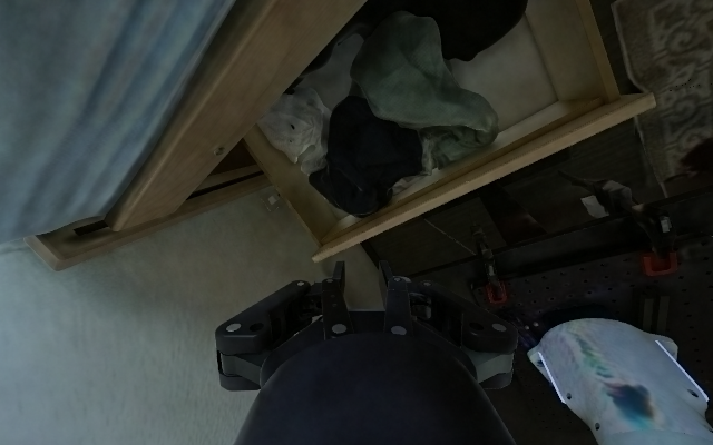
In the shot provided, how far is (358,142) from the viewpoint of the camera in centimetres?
44.0

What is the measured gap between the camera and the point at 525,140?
0.367 m

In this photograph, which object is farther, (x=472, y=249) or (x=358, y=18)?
(x=472, y=249)

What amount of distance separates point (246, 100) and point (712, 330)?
756 mm

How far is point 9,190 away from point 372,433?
1.269 ft

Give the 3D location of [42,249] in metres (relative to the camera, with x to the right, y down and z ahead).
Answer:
(-0.488, 0.043, 0.347)

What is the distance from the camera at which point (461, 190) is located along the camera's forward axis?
0.384 m

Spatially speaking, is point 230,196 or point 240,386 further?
point 230,196

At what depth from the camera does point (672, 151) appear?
779mm

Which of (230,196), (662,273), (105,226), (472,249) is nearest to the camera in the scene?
(662,273)

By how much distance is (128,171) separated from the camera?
299 millimetres

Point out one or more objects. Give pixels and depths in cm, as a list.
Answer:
- grey-green clothing (398, 90): 37.6 cm
- dark navy clothing (355, 180): 45.4 cm

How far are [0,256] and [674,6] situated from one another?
1696 mm

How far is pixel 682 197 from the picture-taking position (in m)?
0.311

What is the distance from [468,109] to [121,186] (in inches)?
21.42

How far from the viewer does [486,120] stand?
14.75 inches

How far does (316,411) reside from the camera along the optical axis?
42mm

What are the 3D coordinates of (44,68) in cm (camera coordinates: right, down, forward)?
(-19.4, -9.6, 13.8)
